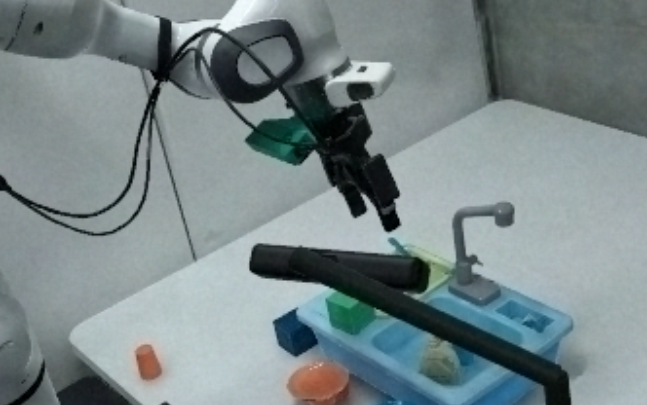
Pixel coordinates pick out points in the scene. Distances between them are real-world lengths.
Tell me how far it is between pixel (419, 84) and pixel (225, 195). Pixel (419, 84) and pixel (225, 195) sit about 56 cm from each other.
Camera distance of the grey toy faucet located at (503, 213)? From the lens, the grey toy faucet located at (503, 213) is about 155 cm away.
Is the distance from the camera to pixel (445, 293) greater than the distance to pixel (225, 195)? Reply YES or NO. NO.
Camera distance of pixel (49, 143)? From where the picture was taken, pixel (49, 143) is about 190 cm away.
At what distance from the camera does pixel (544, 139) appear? Seen from the camera, pixel (544, 139) lies at a depth of 236 cm.
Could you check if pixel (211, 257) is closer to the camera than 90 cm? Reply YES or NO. NO.
